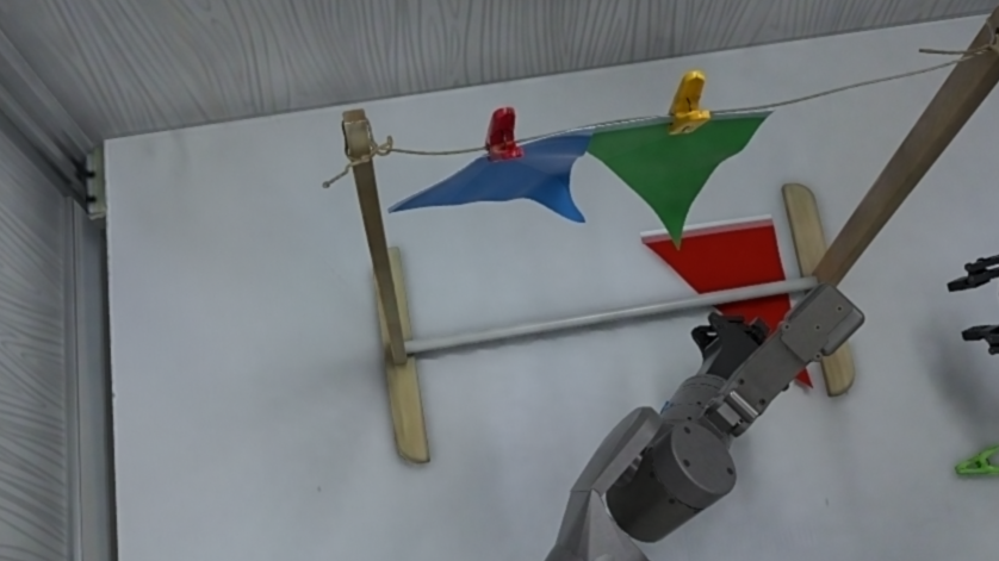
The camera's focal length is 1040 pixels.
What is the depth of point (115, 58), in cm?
100.5
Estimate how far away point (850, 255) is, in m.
0.921
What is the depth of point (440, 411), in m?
1.028
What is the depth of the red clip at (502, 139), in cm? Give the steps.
Real size: about 2.8 cm
Endpoints: (496, 109), (506, 159)
Size in pixels = sqrt((506 - 496)^2 + (159 - 109)^2) = 51 px
Depth = focal length * real size / size in pixels = 1040 * 2.8 / 51 = 57.1 cm
